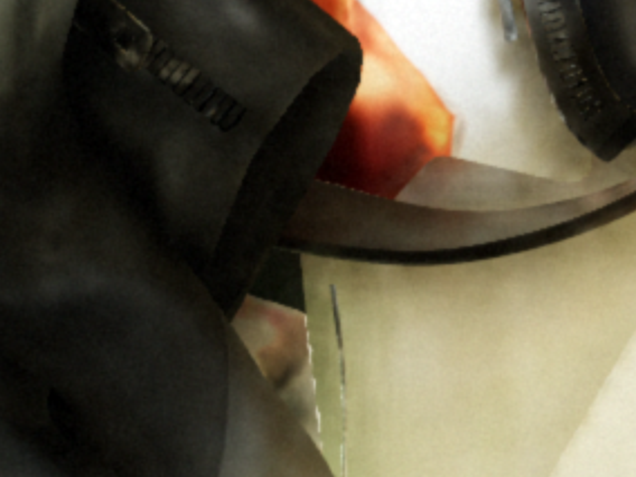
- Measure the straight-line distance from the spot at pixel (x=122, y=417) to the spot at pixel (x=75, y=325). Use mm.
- 11 mm
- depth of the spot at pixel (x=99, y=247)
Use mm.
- 124 mm
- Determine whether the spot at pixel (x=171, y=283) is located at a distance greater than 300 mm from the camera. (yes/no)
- no
